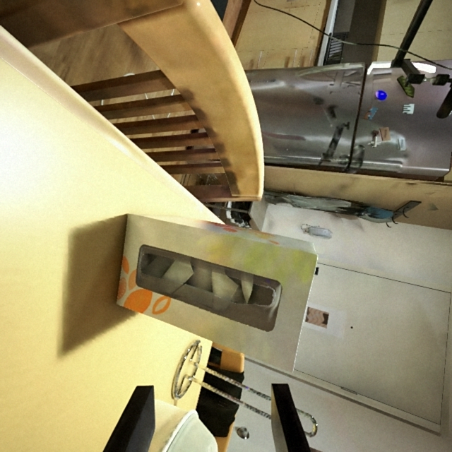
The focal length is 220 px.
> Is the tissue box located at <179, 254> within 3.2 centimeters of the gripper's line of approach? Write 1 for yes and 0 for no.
0
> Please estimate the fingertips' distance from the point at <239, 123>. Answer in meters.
0.342 meters.
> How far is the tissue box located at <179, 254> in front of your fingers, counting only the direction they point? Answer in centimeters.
15.8 centimeters.
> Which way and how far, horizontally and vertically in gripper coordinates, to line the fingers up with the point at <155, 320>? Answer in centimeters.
Left 11.8 centimeters, then down 11.0 centimeters.
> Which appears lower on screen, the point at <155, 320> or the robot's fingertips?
The robot's fingertips.
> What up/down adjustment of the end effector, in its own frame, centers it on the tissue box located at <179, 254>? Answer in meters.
Up 0.032 meters.
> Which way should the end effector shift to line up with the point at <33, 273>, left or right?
Left.
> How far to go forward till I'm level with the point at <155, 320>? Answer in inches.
10.9 inches.
